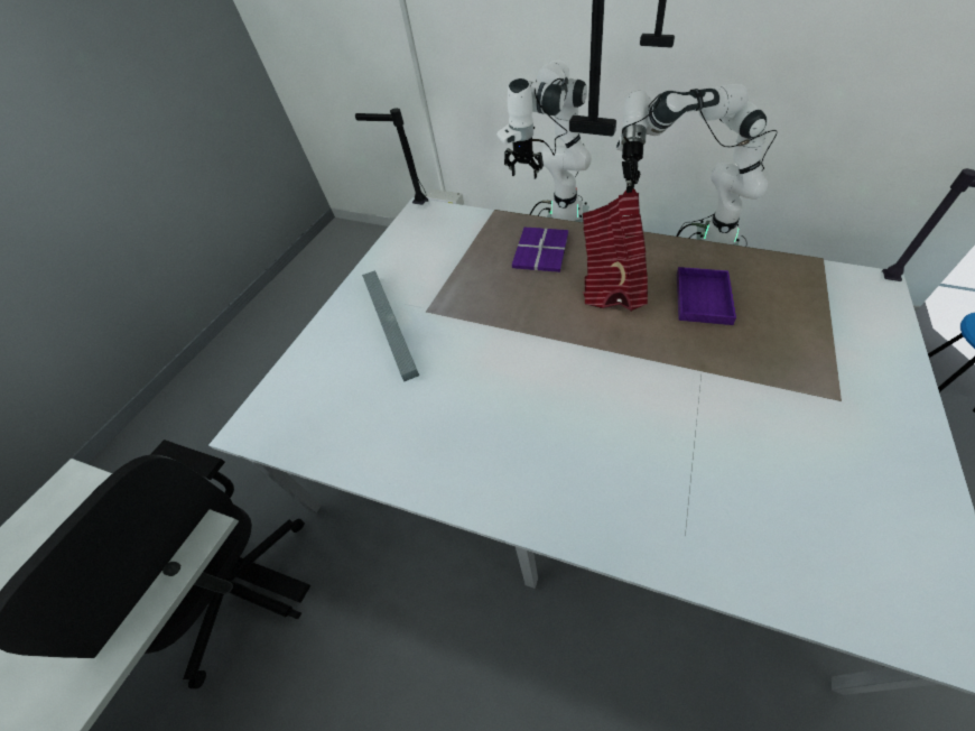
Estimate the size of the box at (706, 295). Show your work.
True size ≈ 22.6 cm
Endpoints: (677, 293), (732, 298)
Size in pixels = √((732 − 677)² + (298 − 293)²) = 55 px
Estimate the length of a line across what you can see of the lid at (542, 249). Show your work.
True size ≈ 22.5 cm
Endpoints: (517, 247), (564, 251)
Size in pixels = √((564 − 517)² + (251 − 247)²) = 47 px
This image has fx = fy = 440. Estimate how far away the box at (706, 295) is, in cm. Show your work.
Distance = focal length × true size ÷ size in pixels = 440 × 22.6 ÷ 55 = 180.8 cm
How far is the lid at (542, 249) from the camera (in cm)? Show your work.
Distance = focal length × true size ÷ size in pixels = 440 × 22.5 ÷ 47 = 210.6 cm
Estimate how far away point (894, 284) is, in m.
1.90
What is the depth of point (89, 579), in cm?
107.3
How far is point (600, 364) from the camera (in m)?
1.67
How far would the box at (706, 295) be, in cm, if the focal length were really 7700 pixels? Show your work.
Distance = focal length × true size ÷ size in pixels = 7700 × 22.6 ÷ 55 = 3164.0 cm
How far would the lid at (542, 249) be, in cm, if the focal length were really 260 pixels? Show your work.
Distance = focal length × true size ÷ size in pixels = 260 × 22.5 ÷ 47 = 124.5 cm
